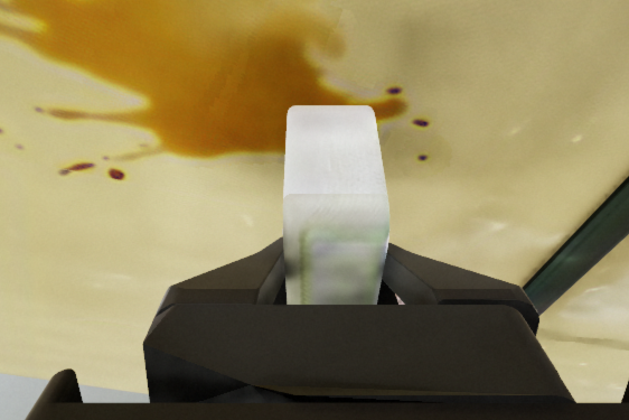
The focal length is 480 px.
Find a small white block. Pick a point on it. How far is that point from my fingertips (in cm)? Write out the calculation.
Where the fingertips would meet: pixel (329, 253), depth ≈ 17.3 cm
Small white block: pixel (327, 186), depth ≈ 13.1 cm
Ahead = object depth - fingertip depth = 13.1 - 17.3 = -4.2 cm
Right of the fingertips ≈ -0.2 cm
Down from the fingertips ≈ -2.4 cm
Straight-line distance = sqrt(ahead^2 + right^2 + down^2) = sqrt((-4.2)^2 + (-0.2)^2 + (-2.4)^2) = 4.8 cm
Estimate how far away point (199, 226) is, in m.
0.26
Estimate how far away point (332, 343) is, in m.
0.09
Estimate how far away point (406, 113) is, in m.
0.20
